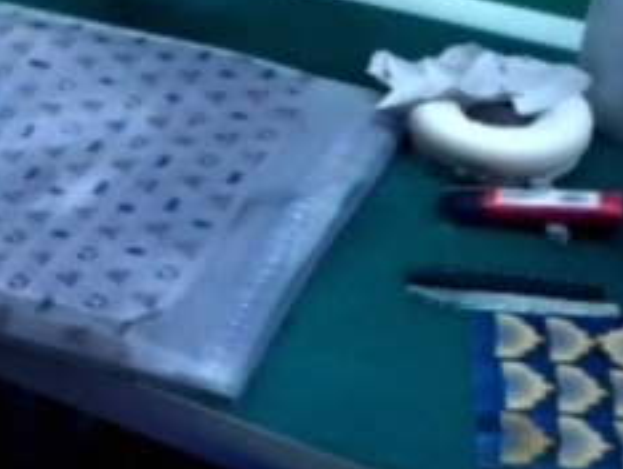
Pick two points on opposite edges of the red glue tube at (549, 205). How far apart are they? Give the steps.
True size ~ 6.7 cm
Edge pixels: (479, 203), (622, 209)
Size in pixels = sqrt((622 - 479)**2 + (209 - 203)**2) = 143 px
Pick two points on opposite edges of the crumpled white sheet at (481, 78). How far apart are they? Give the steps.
True size ~ 11.3 cm
Edge pixels: (373, 78), (591, 78)
Size in pixels = 591 - 373 = 218 px
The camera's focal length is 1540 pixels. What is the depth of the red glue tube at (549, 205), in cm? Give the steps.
Distance from the camera = focal length * true size / size in pixels = 1540 * 6.7 / 143 = 72.2 cm
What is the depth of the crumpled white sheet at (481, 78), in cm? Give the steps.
Distance from the camera = focal length * true size / size in pixels = 1540 * 11.3 / 218 = 79.8 cm
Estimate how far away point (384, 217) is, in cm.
76.5
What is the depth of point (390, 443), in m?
0.63
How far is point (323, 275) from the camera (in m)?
0.73
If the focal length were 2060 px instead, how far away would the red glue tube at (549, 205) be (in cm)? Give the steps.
Distance from the camera = focal length * true size / size in pixels = 2060 * 6.7 / 143 = 96.5 cm
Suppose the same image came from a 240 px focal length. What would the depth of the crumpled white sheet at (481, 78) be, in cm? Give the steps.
Distance from the camera = focal length * true size / size in pixels = 240 * 11.3 / 218 = 12.4 cm
